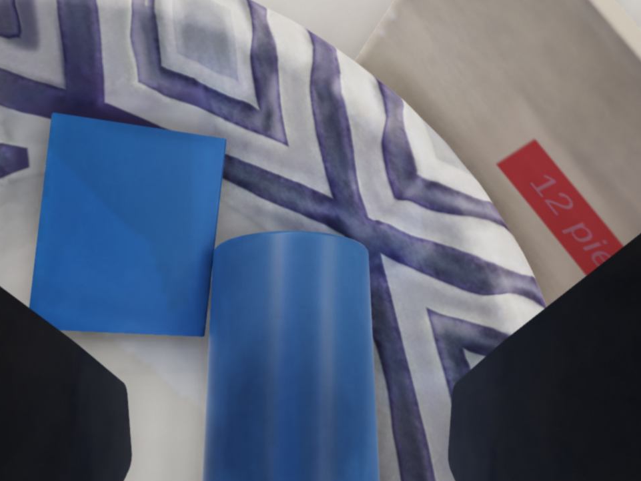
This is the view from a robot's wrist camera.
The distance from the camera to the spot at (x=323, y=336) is 0.08 m.
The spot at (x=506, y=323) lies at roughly 0.09 m from the camera.
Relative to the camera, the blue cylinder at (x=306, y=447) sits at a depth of 0.08 m.
